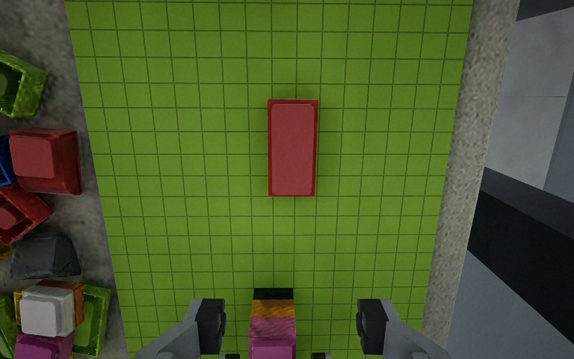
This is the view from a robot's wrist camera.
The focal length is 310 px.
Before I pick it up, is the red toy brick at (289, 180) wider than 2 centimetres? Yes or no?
Yes
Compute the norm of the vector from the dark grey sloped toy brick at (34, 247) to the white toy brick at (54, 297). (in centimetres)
4 centimetres
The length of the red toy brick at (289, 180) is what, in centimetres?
6 centimetres
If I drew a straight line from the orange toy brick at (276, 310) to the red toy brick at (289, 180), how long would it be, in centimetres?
10 centimetres
